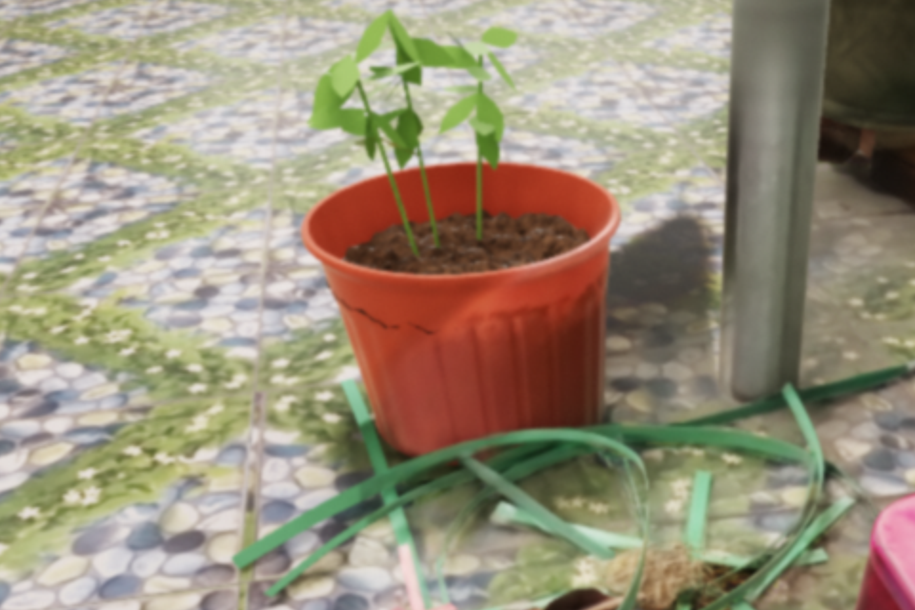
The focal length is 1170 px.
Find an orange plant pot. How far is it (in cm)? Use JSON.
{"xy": [448, 292], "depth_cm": 117.0}
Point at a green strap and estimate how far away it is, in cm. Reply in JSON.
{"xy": [290, 527], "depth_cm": 122.9}
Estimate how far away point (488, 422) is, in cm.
128.5
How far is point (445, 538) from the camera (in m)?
1.223
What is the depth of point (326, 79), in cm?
122.7
